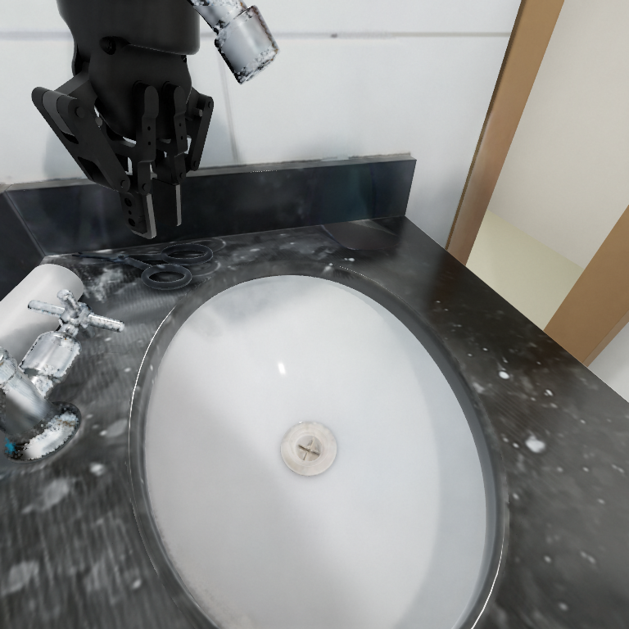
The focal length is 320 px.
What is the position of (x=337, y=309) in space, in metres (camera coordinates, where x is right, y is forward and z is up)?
(0.028, 0.376, 0.006)

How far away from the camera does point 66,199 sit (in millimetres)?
331

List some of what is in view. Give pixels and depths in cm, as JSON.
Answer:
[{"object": "sink drain fitting", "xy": [308, 457], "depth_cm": 36.9}, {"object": "chrome tap", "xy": [59, 421], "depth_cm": 19.6}, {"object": "scissors", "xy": [156, 285], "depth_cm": 31.1}]

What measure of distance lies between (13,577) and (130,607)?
60mm

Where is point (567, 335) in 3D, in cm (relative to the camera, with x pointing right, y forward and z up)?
(81.8, 102.8, -6.8)

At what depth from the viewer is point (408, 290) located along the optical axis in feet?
1.055

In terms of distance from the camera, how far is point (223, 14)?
12.0cm

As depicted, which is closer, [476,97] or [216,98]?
[216,98]

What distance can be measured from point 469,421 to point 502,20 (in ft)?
1.430

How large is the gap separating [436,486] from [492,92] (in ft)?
1.515

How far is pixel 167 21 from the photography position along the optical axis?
0.173m

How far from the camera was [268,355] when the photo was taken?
14.76 inches

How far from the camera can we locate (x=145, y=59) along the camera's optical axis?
0.195 meters

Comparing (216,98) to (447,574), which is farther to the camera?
(216,98)

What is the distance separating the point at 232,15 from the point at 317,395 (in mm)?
321

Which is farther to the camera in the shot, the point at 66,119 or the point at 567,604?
the point at 66,119

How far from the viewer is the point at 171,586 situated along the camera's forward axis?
148mm

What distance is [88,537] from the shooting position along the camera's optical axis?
0.528 feet
